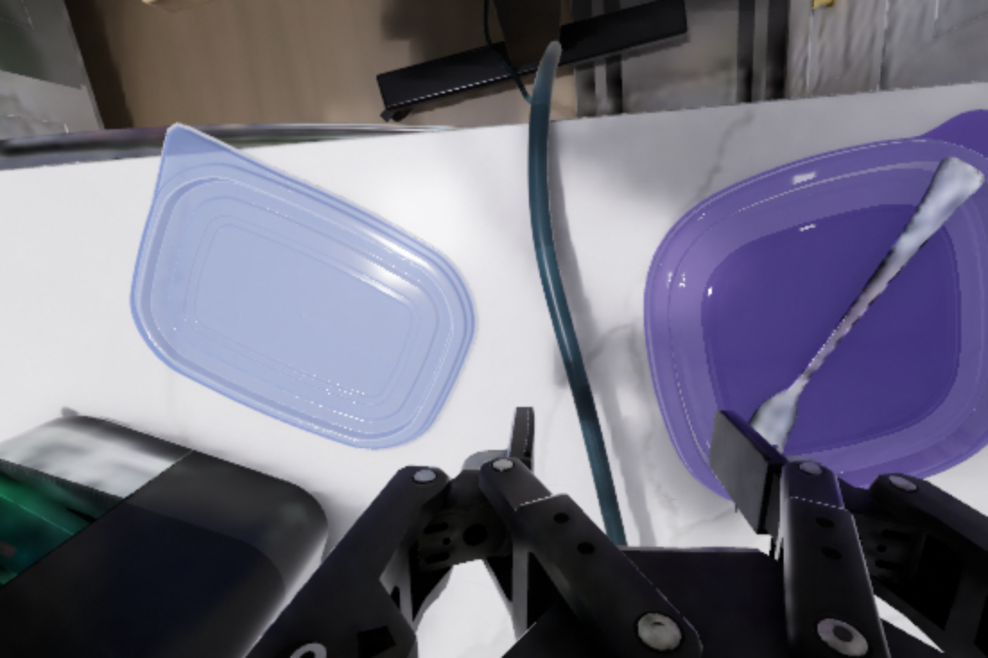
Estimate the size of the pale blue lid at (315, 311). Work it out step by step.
Physical size ≈ 15.9 cm
Edge pixels: (141, 231), (460, 377)
Size in the image = √((460 - 141)² + (377 - 231)²) = 351 px
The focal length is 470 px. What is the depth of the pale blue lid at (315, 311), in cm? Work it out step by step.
Depth = focal length × physical size / size in the image = 470 × 15.9 / 351 = 21.3 cm
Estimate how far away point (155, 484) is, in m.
0.224
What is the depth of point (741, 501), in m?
0.138
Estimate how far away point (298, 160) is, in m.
0.214
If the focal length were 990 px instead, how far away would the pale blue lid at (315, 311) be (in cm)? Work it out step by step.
Depth = focal length × physical size / size in the image = 990 × 15.9 / 351 = 44.8 cm
